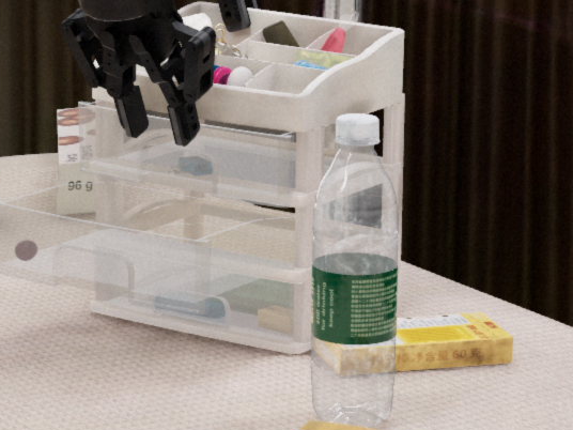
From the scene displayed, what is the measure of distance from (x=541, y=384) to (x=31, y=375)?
39.4cm

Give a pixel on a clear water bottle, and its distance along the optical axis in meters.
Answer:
(356, 286), 2.078 meters

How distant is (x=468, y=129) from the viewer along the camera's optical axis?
9.935ft

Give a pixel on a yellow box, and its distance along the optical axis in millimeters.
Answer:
[415,334], 2275 millimeters

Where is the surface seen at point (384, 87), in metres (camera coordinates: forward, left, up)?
(2.335, -0.079, 0.104)

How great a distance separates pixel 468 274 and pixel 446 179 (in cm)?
10.4

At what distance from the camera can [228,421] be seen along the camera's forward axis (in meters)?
2.129

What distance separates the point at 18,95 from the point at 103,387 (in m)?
1.038

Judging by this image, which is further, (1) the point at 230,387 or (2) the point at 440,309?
(2) the point at 440,309

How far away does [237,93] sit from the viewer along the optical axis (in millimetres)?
2269

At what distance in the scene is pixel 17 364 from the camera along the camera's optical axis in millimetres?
2260

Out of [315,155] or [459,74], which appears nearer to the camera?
[315,155]

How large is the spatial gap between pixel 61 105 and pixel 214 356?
954mm

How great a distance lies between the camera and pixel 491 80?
2.993 metres

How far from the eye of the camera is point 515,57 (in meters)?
2.962

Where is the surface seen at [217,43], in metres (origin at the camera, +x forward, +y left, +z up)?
(2.339, 0.056, 0.139)

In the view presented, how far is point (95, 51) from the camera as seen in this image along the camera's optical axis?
2.267 meters

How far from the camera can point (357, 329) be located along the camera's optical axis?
2.087 meters

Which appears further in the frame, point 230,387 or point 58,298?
point 58,298
